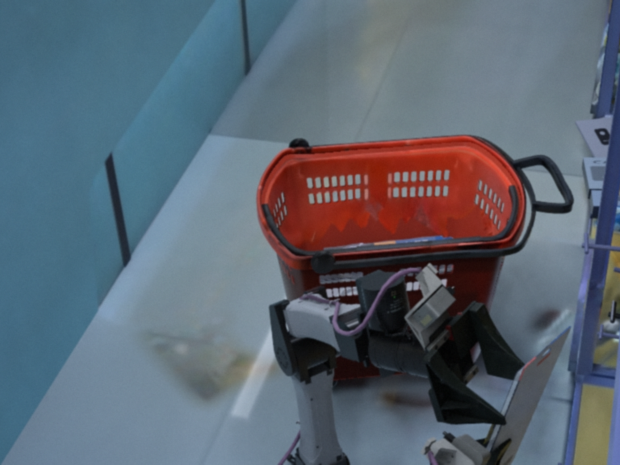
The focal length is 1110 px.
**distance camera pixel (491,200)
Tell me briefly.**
218 centimeters.

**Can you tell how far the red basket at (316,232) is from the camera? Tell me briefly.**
It's roughly 228 centimeters from the lens.

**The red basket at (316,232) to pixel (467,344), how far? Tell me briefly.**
Close to 91 centimeters.

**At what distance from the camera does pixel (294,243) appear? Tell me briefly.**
Looks like 225 centimeters.

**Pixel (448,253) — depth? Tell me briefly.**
Around 192 centimeters.

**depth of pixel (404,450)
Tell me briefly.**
About 207 centimeters from the camera.

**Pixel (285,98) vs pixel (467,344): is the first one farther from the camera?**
Yes

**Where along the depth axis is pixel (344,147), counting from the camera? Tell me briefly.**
Somewhere near 220 centimeters.

